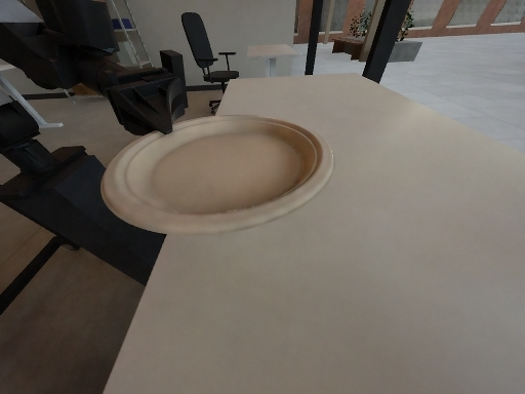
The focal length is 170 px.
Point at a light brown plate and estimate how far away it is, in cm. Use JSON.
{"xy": [220, 173], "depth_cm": 17.9}
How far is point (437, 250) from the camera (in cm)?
24.9
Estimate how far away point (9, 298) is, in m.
0.816
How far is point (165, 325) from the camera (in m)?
0.198
